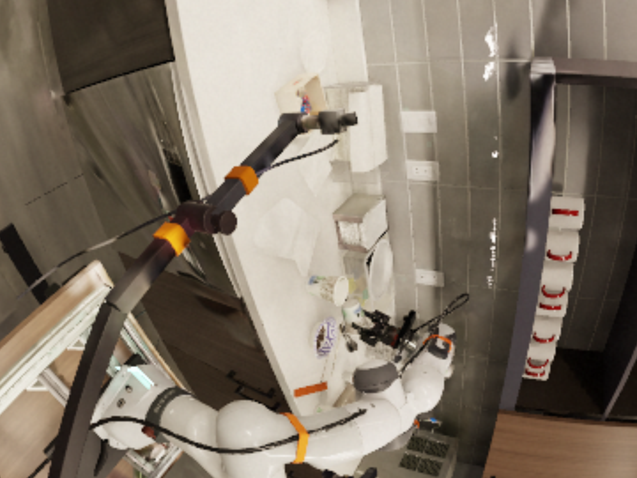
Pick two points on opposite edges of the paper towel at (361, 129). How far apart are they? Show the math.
Actual size ≈ 23.2 cm
Edges: (360, 92), (363, 171)
Apparent size = √((363 - 360)² + (171 - 92)²) = 79 px
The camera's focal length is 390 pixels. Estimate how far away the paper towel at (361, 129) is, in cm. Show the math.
Depth = focal length × actual size / apparent size = 390 × 23.2 / 79 = 114.5 cm
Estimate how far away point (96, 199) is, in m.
1.170
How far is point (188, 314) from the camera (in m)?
1.210
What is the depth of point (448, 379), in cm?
165.1
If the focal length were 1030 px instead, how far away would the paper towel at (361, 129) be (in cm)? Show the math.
Depth = focal length × actual size / apparent size = 1030 × 23.2 / 79 = 302.5 cm
